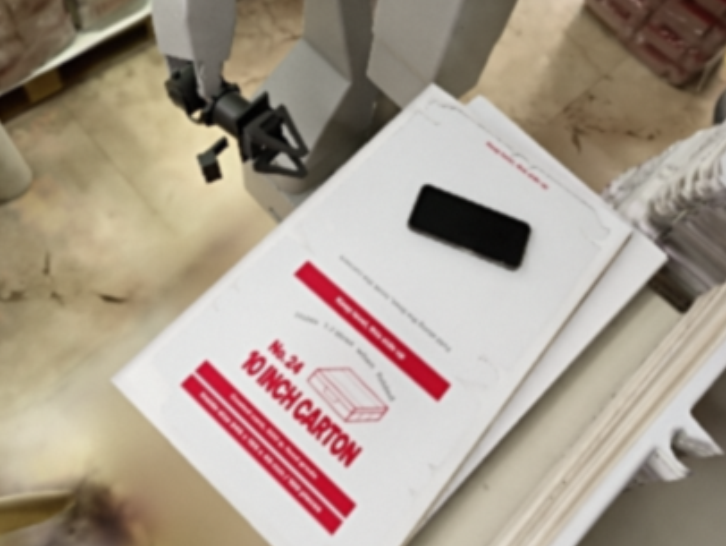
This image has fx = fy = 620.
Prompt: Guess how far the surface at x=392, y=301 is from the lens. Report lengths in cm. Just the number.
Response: 83.6

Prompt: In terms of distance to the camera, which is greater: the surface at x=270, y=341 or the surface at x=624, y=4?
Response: surface at x=624, y=4

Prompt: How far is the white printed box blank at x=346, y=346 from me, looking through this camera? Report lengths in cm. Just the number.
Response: 80.5

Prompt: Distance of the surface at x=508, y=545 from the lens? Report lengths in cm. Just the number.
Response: 73.0

